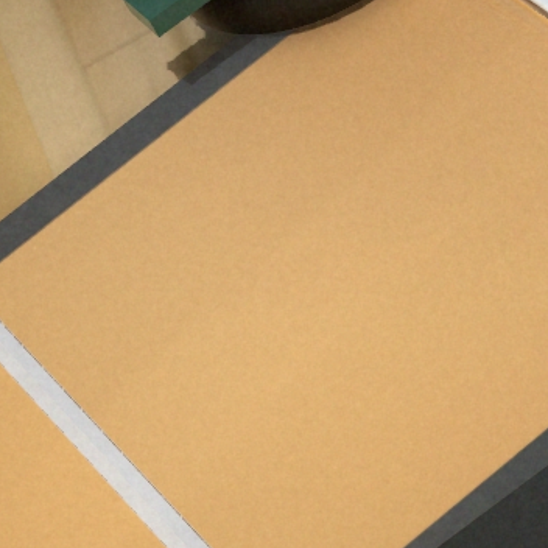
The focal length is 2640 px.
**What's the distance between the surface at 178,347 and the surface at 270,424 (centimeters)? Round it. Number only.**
5

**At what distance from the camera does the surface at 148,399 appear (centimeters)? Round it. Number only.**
74

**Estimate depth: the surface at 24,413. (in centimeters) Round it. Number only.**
76

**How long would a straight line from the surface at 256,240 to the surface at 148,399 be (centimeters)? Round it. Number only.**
6

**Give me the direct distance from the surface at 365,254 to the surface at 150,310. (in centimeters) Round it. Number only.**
7

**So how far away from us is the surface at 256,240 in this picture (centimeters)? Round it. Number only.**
77

